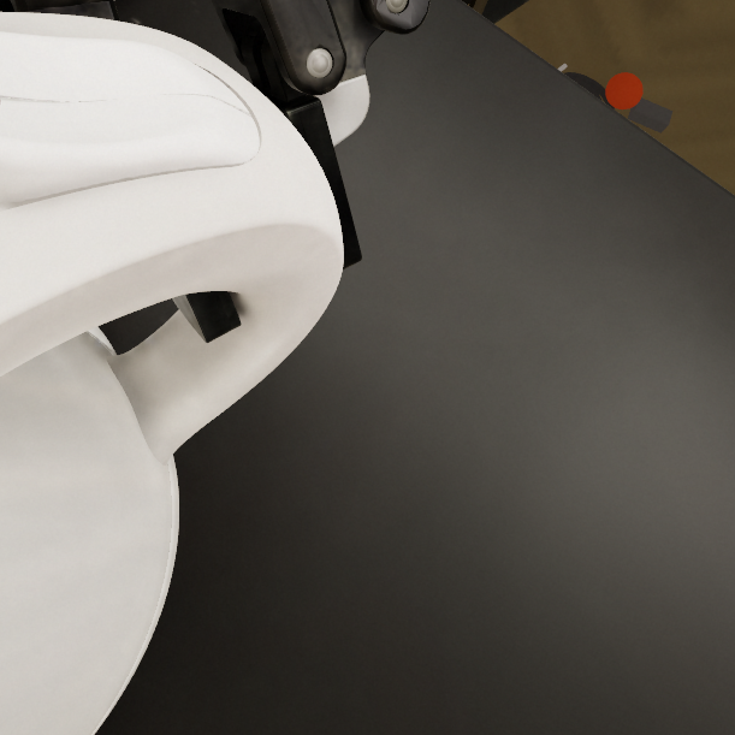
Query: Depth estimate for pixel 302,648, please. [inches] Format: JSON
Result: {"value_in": 10.8}
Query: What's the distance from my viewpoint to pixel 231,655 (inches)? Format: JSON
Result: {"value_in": 10.7}
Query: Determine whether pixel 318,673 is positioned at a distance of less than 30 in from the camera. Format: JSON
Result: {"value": true}
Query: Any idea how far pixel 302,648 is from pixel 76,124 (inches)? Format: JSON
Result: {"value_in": 9.7}
